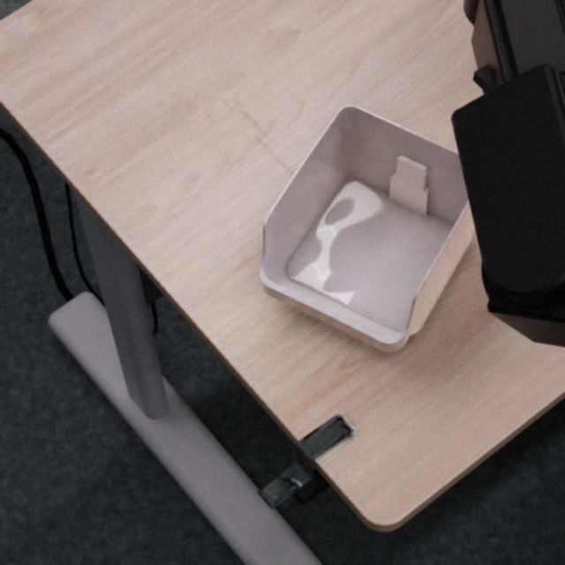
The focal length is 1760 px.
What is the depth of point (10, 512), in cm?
204.9
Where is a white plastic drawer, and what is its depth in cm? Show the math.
Position in the image: (359, 260)
Opposite edges: (323, 321), (415, 132)
Span in the image = √((415 − 323)² + (321 − 132)²) = 210 px
True span ≈ 17.0 cm
Distance = focal length × true span / span in the image = 1760 × 17.0 / 210 = 142.5 cm
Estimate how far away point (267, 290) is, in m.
1.423
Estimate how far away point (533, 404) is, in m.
1.426
